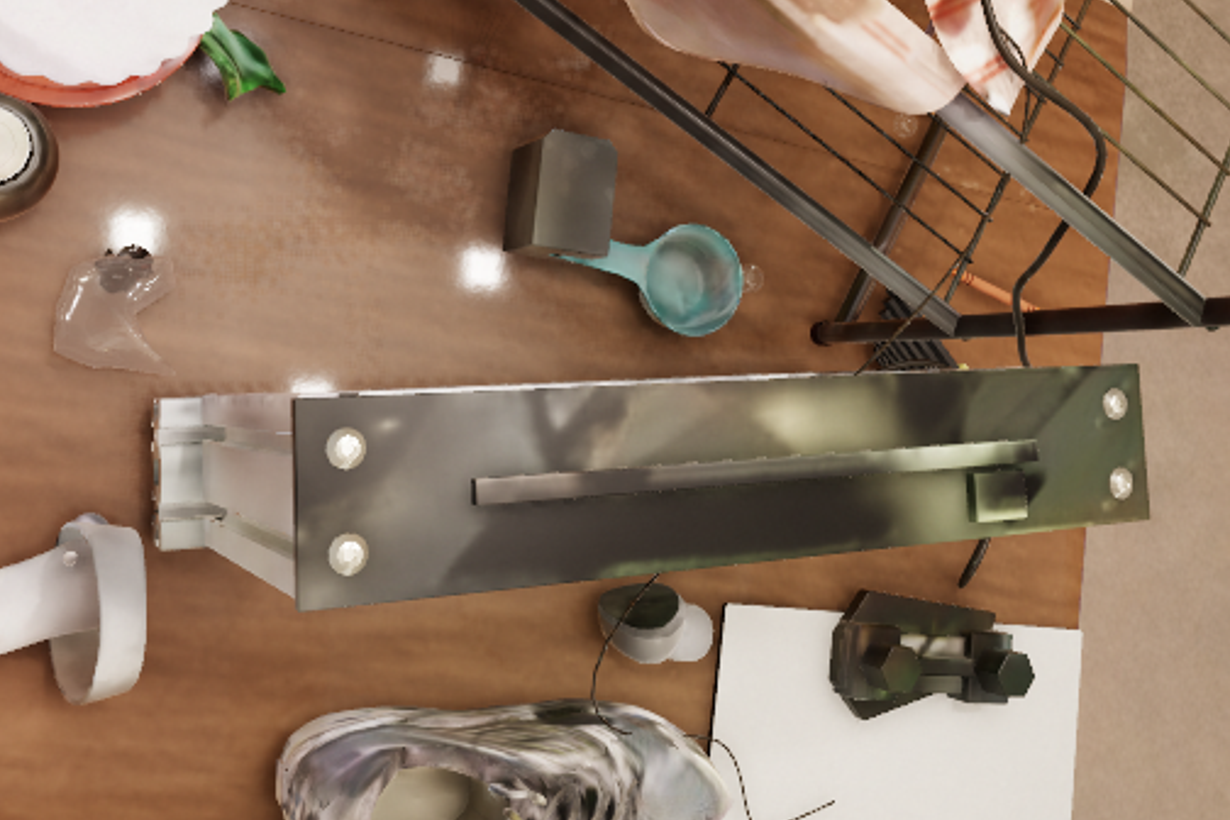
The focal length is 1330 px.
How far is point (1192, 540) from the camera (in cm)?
207.5
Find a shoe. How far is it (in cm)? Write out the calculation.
Location: (582, 804)
Endpoints: (281, 805), (727, 786)
Span in the image = √((727 - 281)² + (805 - 786)²) = 446 px
Real span ≈ 25.5 cm
Distance from the camera = focal length · real span / span in the image = 1330 · 25.5 / 446 = 76.0 cm
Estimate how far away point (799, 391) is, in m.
0.588
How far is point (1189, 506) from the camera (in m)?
2.081
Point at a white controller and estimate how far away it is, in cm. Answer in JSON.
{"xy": [101, 560], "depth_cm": 63.6}
